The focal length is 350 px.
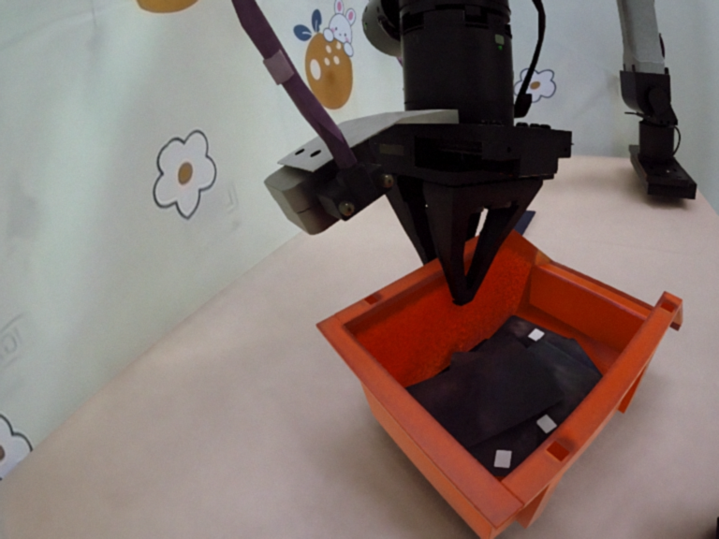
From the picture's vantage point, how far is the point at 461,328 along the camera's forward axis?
0.215m

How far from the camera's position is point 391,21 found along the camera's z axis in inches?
6.88

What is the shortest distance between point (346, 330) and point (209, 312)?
298 mm

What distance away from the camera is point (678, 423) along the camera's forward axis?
0.144 meters

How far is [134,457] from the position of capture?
0.222m

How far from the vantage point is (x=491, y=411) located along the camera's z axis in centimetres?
17.1

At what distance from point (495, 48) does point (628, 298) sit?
0.590ft

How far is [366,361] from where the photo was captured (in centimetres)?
14.3

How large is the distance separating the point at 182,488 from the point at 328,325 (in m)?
0.170

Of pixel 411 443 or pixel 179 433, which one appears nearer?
pixel 411 443

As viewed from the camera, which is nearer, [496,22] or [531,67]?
[496,22]

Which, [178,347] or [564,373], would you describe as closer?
[564,373]

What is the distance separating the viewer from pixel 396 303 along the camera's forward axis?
17.9 centimetres

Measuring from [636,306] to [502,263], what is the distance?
98 mm

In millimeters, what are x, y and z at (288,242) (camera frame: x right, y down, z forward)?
(-108, -41, 530)

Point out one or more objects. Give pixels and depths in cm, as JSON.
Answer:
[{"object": "red-orange box", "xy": [623, 347], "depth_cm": 17.9}, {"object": "dark card", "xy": [575, 348], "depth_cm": 19.3}]

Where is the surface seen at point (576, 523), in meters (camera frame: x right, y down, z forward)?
(0.112, 0.132, 0.125)

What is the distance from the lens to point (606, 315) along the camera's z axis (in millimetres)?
186
